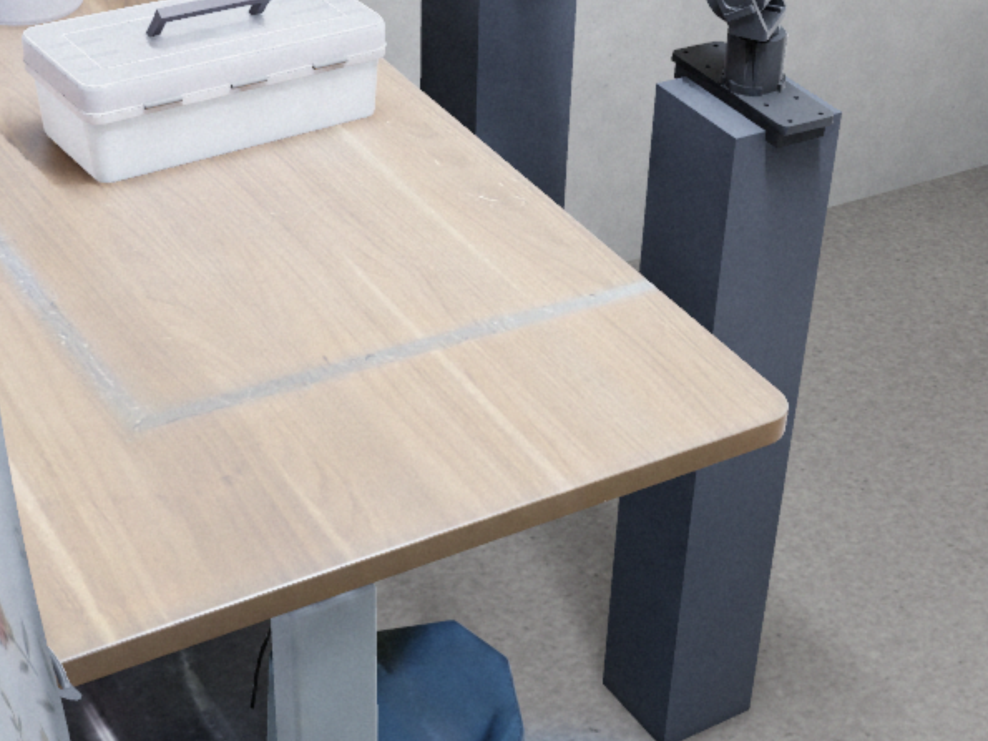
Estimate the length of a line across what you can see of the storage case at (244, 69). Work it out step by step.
Real span ≈ 32.1 cm
Edges: (40, 111), (384, 42)
Apparent span = √((384 − 40)² + (111 − 42)²) = 351 px
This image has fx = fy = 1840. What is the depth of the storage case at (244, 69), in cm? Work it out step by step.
Distance = focal length × real span / apparent span = 1840 × 32.1 / 351 = 168.3 cm
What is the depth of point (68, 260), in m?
1.54
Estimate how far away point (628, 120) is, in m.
3.17
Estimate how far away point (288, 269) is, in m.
1.56
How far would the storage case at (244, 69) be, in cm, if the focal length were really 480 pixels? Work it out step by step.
Distance = focal length × real span / apparent span = 480 × 32.1 / 351 = 43.9 cm
